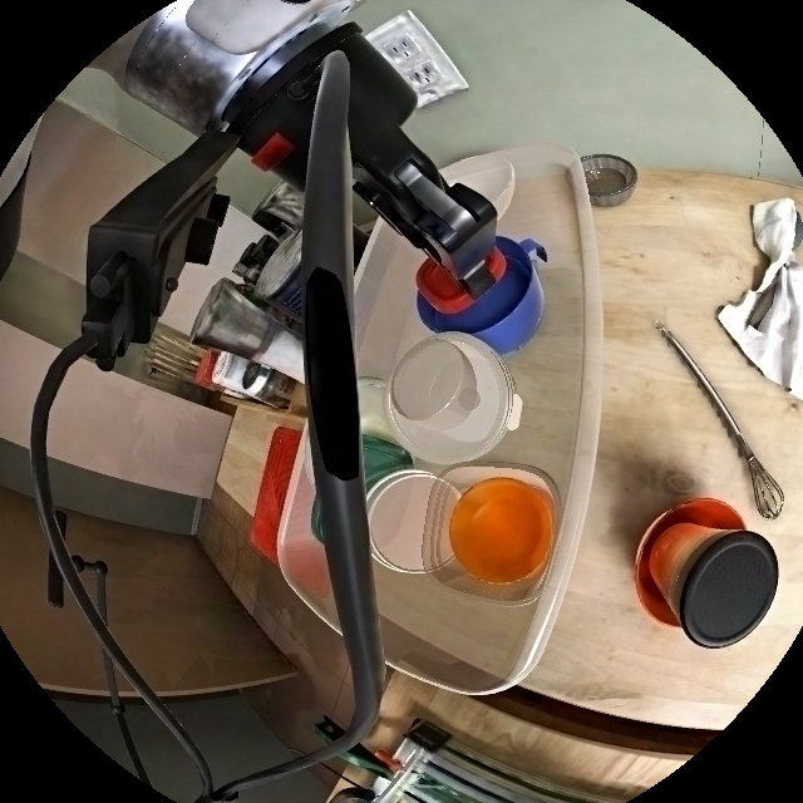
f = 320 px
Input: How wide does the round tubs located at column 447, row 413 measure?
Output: 9.3 cm.
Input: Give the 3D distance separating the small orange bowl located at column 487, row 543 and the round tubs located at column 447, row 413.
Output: 10.6 cm.
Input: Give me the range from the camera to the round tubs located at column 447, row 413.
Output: 19.7 cm.
